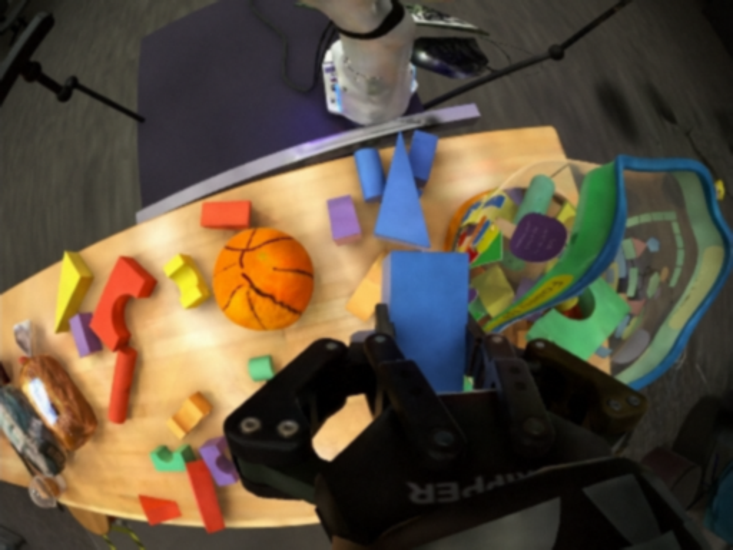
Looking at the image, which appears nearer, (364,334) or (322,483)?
(322,483)

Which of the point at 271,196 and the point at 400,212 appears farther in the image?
the point at 271,196

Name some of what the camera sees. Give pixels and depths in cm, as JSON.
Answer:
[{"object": "long red block", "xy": [208, 504], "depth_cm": 40.4}, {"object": "orange basketball", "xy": [255, 288], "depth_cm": 35.5}, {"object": "red arch block", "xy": [106, 311], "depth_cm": 42.1}, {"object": "blue cylinder", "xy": [370, 159], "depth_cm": 43.7}, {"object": "blue wedge block", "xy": [413, 232], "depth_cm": 39.6}, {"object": "small purple arch block", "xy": [212, 457], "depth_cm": 41.6}]

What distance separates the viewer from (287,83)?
0.59 m

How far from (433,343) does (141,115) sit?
2.782ft

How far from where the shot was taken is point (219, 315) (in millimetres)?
462

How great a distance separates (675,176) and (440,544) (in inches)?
15.56

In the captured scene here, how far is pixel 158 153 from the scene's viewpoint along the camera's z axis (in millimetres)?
584

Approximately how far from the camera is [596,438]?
0.219ft

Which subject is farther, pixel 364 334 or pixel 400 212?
pixel 400 212

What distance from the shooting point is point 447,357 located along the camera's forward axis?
0.464 feet

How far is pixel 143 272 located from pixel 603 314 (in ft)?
2.22

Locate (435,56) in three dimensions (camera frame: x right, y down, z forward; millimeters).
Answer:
(156, -489, 597)

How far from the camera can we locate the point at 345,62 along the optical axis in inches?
16.83

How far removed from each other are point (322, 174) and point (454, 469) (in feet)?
1.52

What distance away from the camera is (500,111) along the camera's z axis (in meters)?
1.54

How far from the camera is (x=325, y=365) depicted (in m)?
0.10

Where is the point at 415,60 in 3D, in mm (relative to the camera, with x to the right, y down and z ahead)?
(109, -472, 598)
